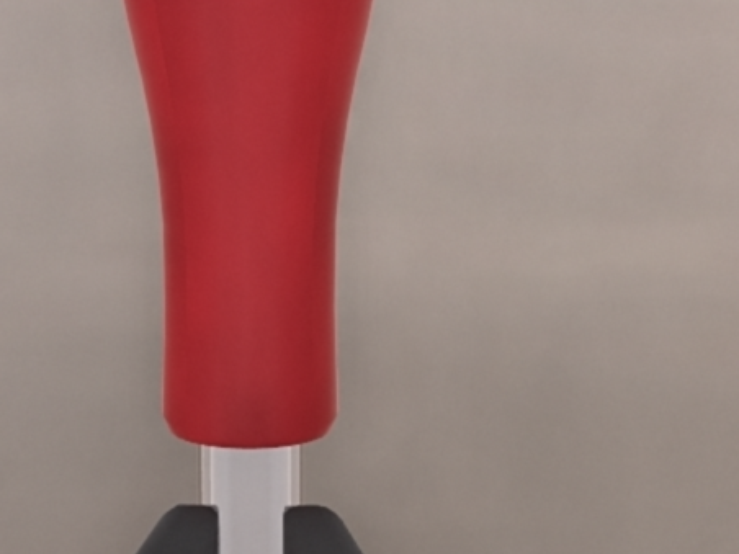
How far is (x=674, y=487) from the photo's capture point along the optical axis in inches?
6.98

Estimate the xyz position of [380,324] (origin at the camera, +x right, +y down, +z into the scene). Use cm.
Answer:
(0.1, 0.4, 17.4)

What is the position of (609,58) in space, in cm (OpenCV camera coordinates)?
(2.1, -1.9, 17.2)

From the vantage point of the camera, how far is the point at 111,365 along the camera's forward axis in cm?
17.3

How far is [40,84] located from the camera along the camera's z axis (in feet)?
0.555

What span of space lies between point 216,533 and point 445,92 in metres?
0.065

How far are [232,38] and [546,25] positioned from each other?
0.218 ft

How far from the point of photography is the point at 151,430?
174 mm

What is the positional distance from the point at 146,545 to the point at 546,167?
70 mm

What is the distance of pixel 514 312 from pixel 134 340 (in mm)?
33

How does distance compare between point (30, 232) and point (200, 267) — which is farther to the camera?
point (30, 232)

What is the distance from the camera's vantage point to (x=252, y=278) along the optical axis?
114 millimetres

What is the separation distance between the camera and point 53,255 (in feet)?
0.562

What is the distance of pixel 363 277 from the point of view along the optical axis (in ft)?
0.568

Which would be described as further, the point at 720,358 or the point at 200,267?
the point at 720,358

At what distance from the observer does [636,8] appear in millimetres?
171
